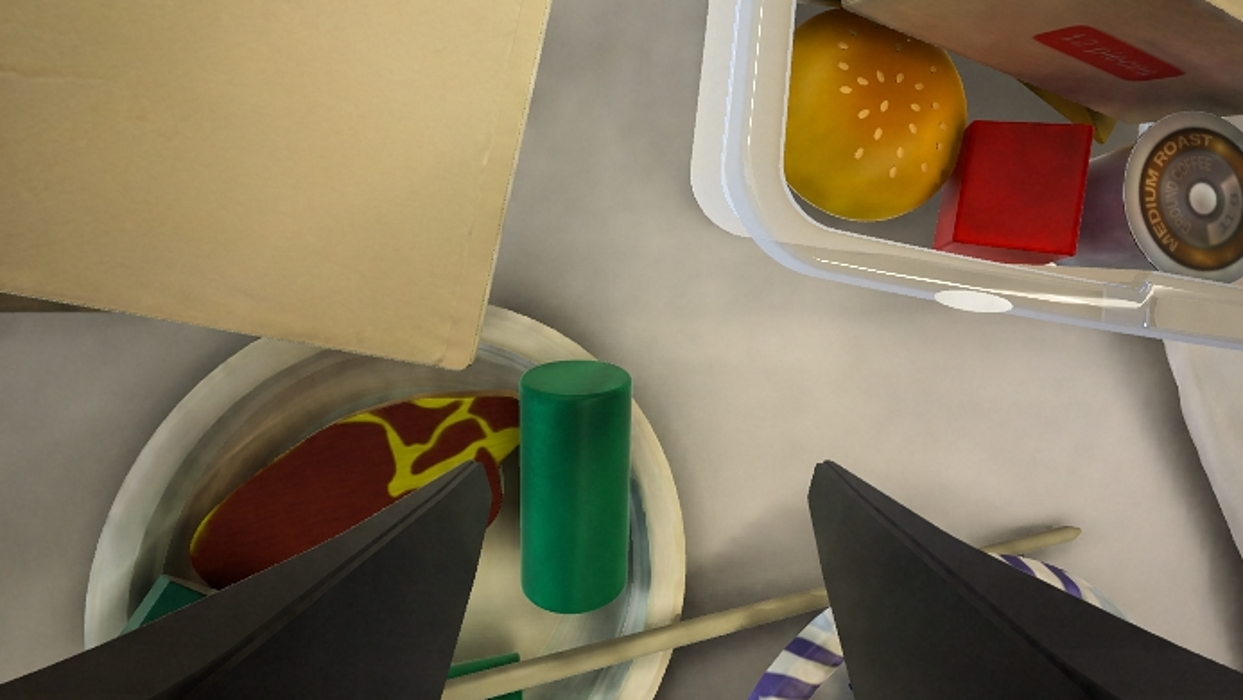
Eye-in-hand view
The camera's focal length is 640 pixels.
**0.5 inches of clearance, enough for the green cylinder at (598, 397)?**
nope

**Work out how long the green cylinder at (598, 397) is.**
2.6 inches

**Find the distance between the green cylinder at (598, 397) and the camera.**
6.2 inches

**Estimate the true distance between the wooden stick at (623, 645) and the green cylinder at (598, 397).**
2.8 inches

